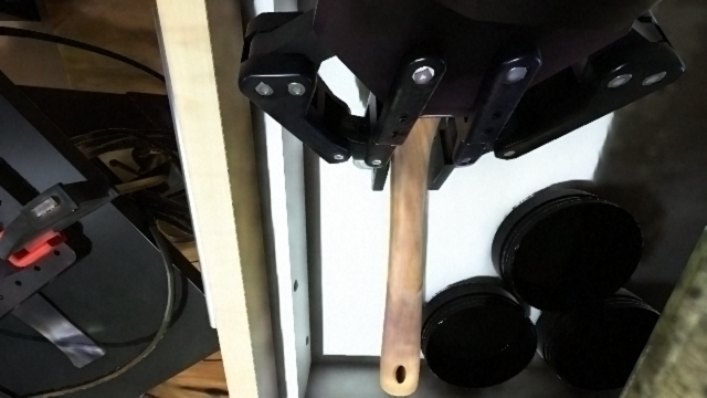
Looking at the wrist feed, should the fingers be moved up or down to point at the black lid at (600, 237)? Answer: Camera frame says down.
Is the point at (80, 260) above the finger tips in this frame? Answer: No.
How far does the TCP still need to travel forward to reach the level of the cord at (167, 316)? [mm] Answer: 73mm from the fingertips.
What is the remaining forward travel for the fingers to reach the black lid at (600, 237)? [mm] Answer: About 53mm, forward only.
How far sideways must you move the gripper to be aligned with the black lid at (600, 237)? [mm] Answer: Close to 166mm to the right.
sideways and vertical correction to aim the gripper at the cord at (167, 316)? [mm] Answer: 186mm to the left and 89mm down, roughly.
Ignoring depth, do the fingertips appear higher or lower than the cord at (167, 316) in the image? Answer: In the image, the fingertips appear higher than the cord at (167, 316).
